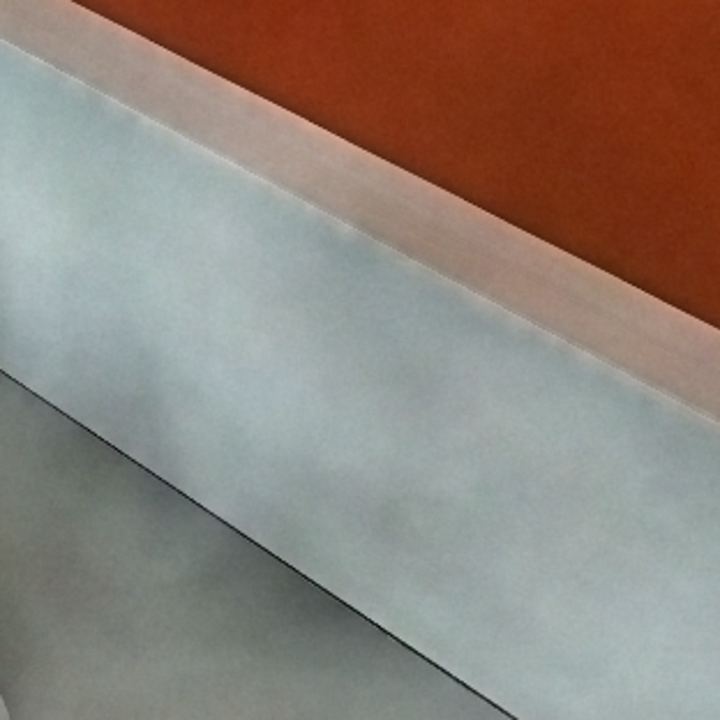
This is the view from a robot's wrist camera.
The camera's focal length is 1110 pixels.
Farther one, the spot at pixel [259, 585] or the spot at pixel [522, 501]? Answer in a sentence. It would be the spot at pixel [259, 585].
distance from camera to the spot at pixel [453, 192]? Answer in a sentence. I'd estimate 18.8cm.
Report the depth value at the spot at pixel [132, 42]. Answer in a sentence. I'd estimate 20.4cm.
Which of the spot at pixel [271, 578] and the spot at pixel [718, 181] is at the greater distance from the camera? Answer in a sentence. That's the spot at pixel [271, 578].
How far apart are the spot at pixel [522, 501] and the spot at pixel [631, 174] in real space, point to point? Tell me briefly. Approximately 5.7cm.
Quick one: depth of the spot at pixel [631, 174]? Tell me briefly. Around 16.9cm.
